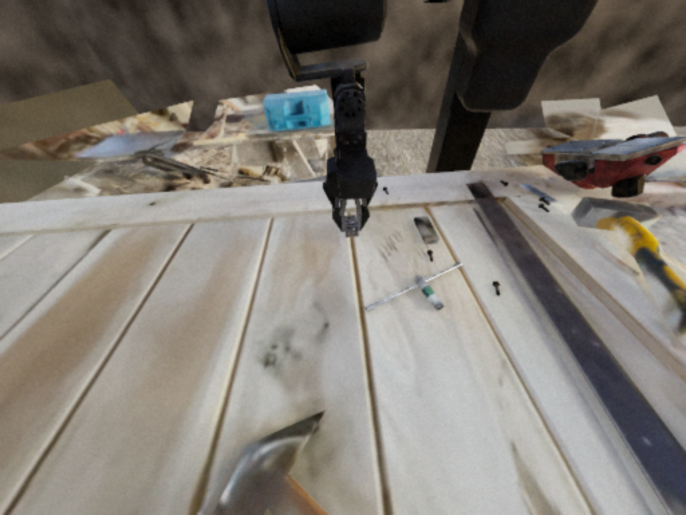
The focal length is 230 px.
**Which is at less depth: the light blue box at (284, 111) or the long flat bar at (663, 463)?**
the long flat bar

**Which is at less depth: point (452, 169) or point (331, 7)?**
point (331, 7)

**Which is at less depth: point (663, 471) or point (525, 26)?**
point (663, 471)

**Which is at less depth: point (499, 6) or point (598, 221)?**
point (598, 221)

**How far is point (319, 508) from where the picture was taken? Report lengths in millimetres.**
206 mm

